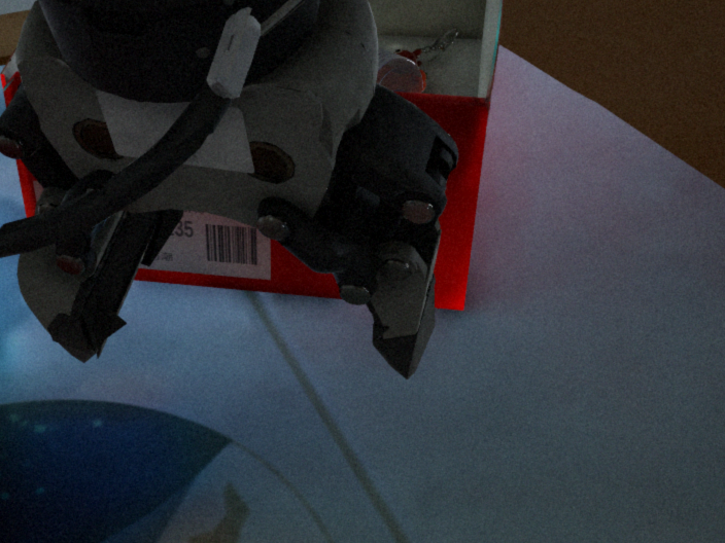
Need to know the nearer one: the surface at x=42, y=92 or the surface at x=32, y=306.
The surface at x=42, y=92.

what depth is the surface at x=301, y=38 at
I need it in mm.
Depth: 228 mm.

Could you tell me how far apart the surface at x=389, y=153 and the surface at x=82, y=239 really are? I need it in mm.
Estimated: 82 mm.

Can you measure the surface at x=301, y=38 to the surface at x=412, y=33? I need it in mm.
It's about 504 mm.

For my depth test, please say which of the surface at x=82, y=239 and the surface at x=412, y=33 is the farther object.
The surface at x=412, y=33 is the more distant one.

Is the surface at x=389, y=153 nearer to the point the photo was taken from than the surface at x=479, y=110?
yes

